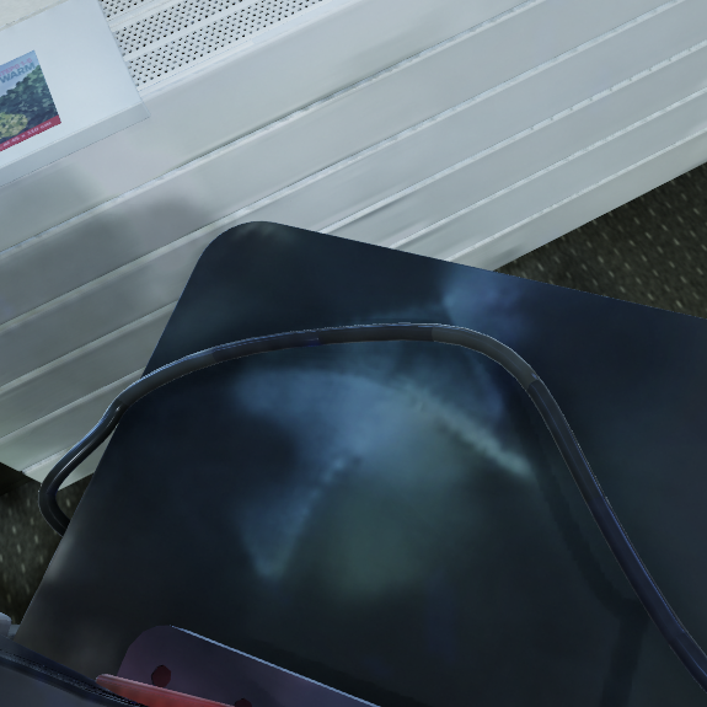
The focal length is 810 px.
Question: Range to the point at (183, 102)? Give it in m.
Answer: 0.531 m

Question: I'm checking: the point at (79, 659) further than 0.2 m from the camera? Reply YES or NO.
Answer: YES

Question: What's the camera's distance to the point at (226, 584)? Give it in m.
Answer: 0.249 m

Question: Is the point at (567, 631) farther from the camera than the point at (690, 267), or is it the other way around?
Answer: the point at (690, 267)

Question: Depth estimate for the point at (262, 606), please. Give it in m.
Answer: 0.244 m

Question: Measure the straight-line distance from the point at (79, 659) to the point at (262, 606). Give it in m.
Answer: 0.057 m

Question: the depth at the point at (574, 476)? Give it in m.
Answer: 0.210 m

